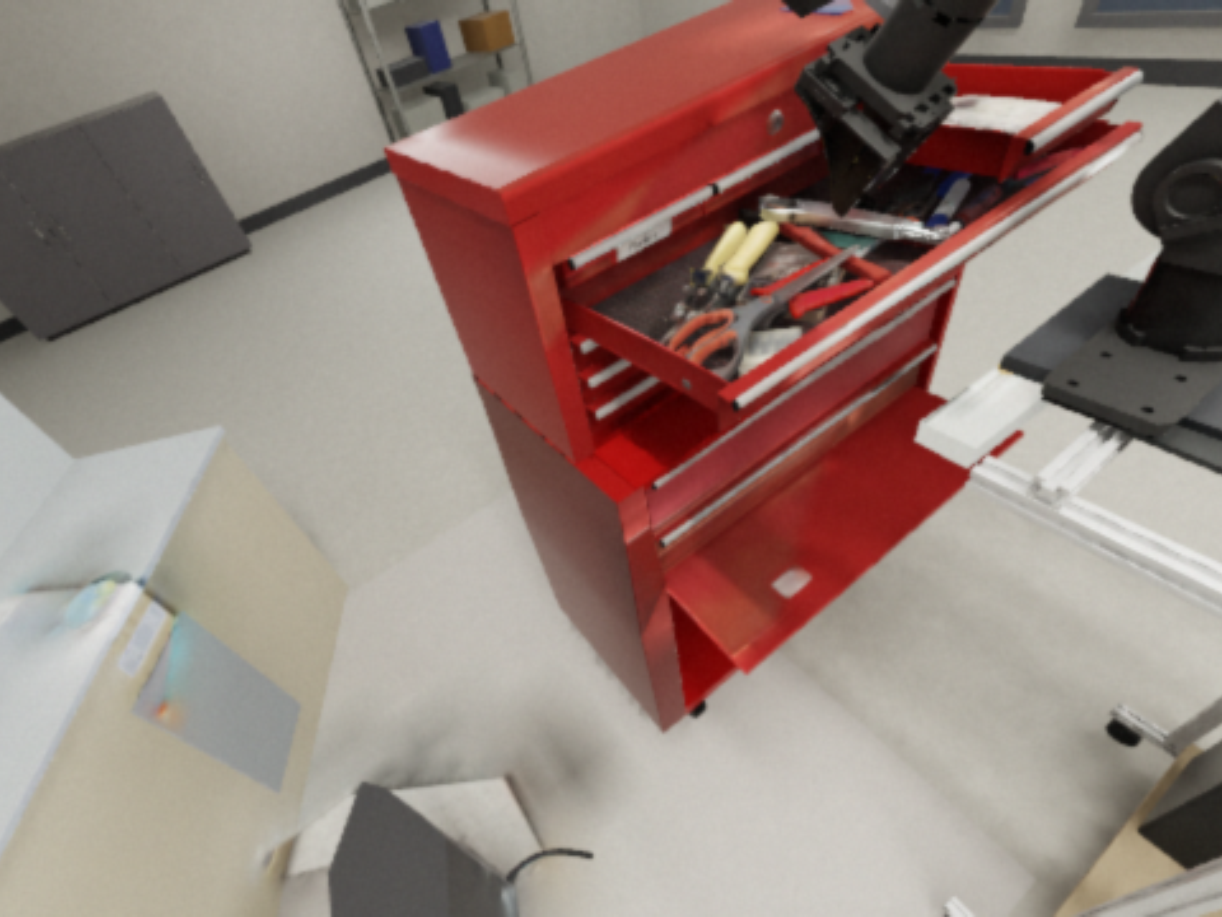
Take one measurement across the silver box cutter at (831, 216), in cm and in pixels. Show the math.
Physical span ≈ 17.0 cm
Opposite edges: (759, 206), (949, 234)
Span in pixels = √((949 − 759)² + (234 − 206)²) = 192 px
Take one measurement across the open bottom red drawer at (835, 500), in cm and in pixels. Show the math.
Physical span ≈ 16.5 cm
Opposite edges: (807, 467), (884, 557)
Span in pixels = √((884 − 807)² + (557 − 467)²) = 118 px
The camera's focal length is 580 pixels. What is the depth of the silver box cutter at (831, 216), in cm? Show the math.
Depth = focal length × physical span ÷ span in pixels = 580 × 17.0 ÷ 192 = 51.4 cm
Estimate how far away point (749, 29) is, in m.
0.632
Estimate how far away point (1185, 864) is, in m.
0.784
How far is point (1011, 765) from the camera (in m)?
0.985
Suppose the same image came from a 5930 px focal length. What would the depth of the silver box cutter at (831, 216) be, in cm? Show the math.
Depth = focal length × physical span ÷ span in pixels = 5930 × 17.0 ÷ 192 = 525.1 cm
